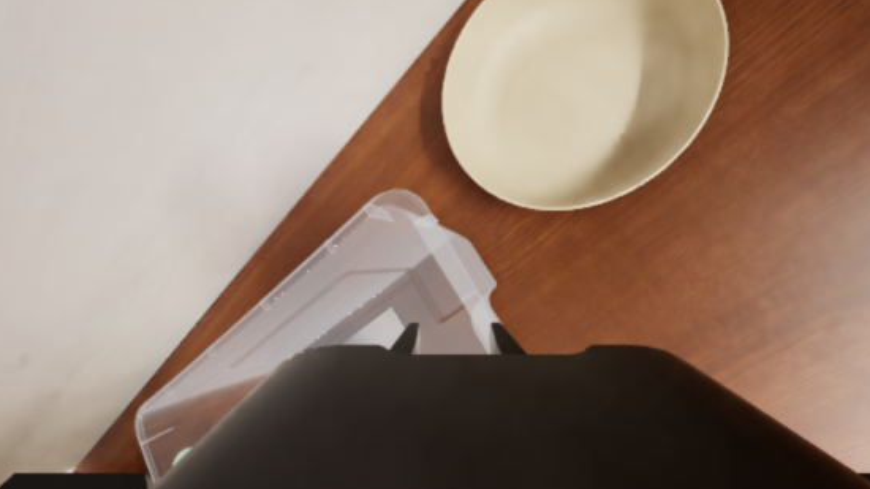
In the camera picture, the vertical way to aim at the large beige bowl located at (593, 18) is up.
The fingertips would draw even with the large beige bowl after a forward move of 23.1 centimetres.
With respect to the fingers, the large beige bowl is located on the right.
